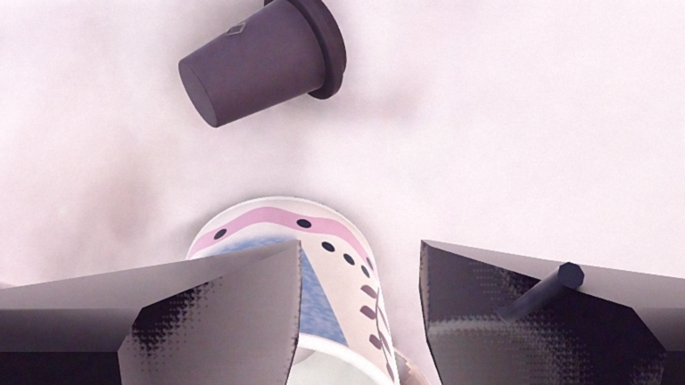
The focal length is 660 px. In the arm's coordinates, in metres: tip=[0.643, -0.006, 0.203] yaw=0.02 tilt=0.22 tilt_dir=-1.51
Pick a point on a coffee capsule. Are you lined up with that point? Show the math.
Coffee capsule: pixel (276, 58)
Going straight down, the gripper lands at: (349, 46)
Gap right in the image ≈ -0.021 m
Gap up in the image ≈ 0.009 m
Image right, in the arm's axes = (cos(yaw), sin(yaw)) = (cos(0.02), sin(0.02)) = (1.000, 0.020)
Image up, in the arm's axes = (-sin(yaw), cos(yaw)) = (-0.020, 1.000)
Move = gap right · image right + gap up · image up = -0.021 · (1.000, 0.020) + 0.009 · (-0.020, 1.000) = (-0.021, 0.009) m
Goal = tip + move = (0.643, -0.006) + (-0.021, 0.009) = (0.622, 0.003) m
Length of the move = √((-0.021)² + 0.009²) = 0.023 m
Lined up (within 0.02 m)? 0.023 ≥ 0.02, so no
